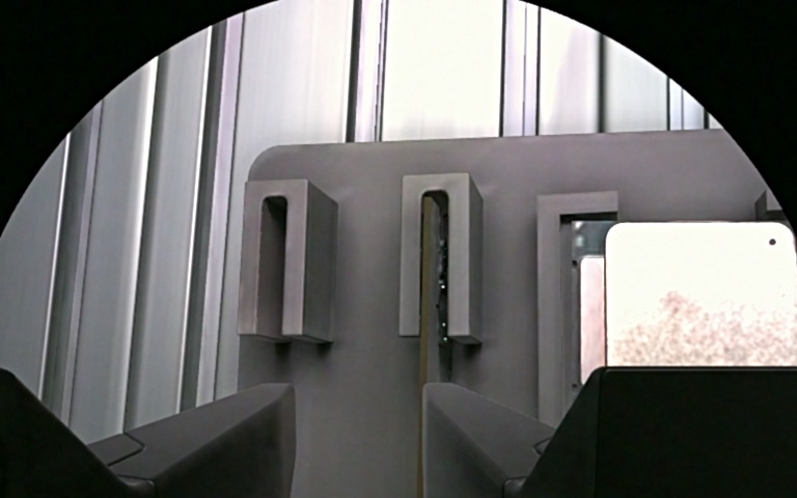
Q1. State the lateral offset of the spot at (346, 167) with respect to the gripper tips. Use cm. Return JSON. Use signs: + is left.
A1. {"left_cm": 0.8}

Q2. State the lateral offset of the spot at (129, 212) with respect to the gripper tips. Use cm. Return JSON. Positive means left.
A2. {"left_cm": 6.7}

Q3. State the lateral offset of the spot at (619, 217) with respect to the gripper tips. Use cm. Return JSON. Count left as positive.
A3. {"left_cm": -5.6}

Q4. on the wrist cam picture how far up or down is the spot at (129, 212) from where the fingers aim
Use cm. Return JSON. Count up as positive.
A4. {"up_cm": 1.2}

Q5. What advance is still needed to bring the fingertips level with the spot at (346, 167) (cm)? Return JSON.
A5. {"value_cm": 10.5}

Q6. From the hand camera, give the spot at (619, 217)'s vertical offset from the gripper centerline. Use cm. Return JSON. Use signs: + is up.
A6. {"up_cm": 1.6}

Q7. To center the gripper's aim on the spot at (346, 167), which vertical direction in the camera picture? Return JSON.
A7. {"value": "up"}

